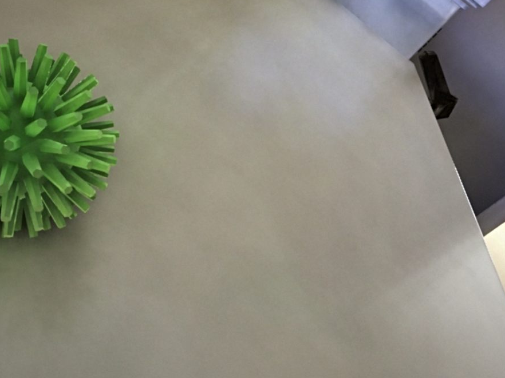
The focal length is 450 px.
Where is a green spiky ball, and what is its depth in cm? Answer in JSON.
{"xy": [30, 122], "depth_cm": 8.2}
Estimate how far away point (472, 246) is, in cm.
28.9
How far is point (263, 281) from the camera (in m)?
0.138
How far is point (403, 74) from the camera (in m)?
0.734
